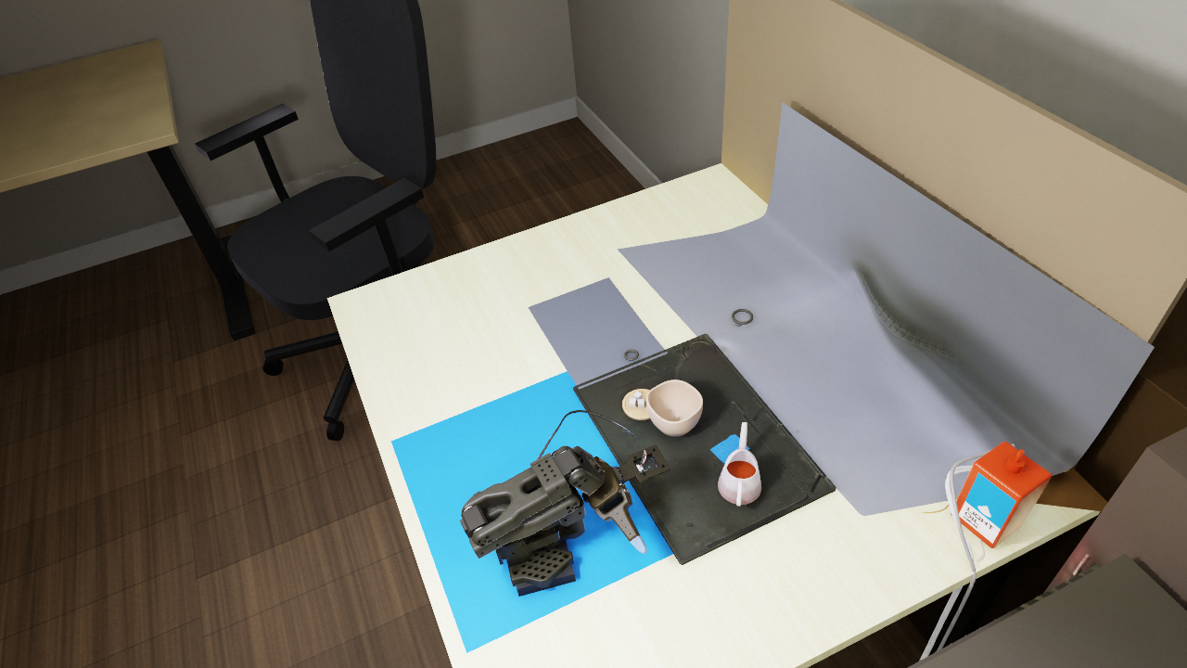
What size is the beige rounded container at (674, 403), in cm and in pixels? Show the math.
Physical size ≈ 8.4 cm
Opposite edges: (651, 420), (701, 395)
Apparent size = √((701 - 651)² + (420 - 395)²) = 56 px
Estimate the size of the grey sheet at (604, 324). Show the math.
Physical size ≈ 16.6 cm
Opposite edges: (551, 346), (635, 312)
Apparent size = √((635 - 551)² + (346 - 312)²) = 91 px
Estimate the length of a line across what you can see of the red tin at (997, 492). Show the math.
Physical size ≈ 9.8 cm
Opposite edges: (968, 476), (1030, 512)
Apparent size = √((1030 - 968)² + (512 - 476)²) = 72 px
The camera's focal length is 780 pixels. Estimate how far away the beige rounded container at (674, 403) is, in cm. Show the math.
Depth = focal length · physical size / apparent size = 780 · 8.4 / 56 = 117.0 cm
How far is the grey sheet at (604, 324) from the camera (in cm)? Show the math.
Depth = focal length · physical size / apparent size = 780 · 16.6 / 91 = 142.3 cm
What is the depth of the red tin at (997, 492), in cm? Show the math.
Depth = focal length · physical size / apparent size = 780 · 9.8 / 72 = 106.2 cm
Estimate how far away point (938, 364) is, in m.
1.244
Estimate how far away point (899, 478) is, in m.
1.127
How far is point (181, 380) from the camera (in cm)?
241.3
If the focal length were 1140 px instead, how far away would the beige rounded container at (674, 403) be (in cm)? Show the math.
Depth = focal length · physical size / apparent size = 1140 · 8.4 / 56 = 171.0 cm
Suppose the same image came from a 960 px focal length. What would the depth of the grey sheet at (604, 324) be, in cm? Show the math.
Depth = focal length · physical size / apparent size = 960 · 16.6 / 91 = 175.1 cm
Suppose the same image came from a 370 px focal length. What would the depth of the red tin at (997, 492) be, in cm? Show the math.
Depth = focal length · physical size / apparent size = 370 · 9.8 / 72 = 50.4 cm
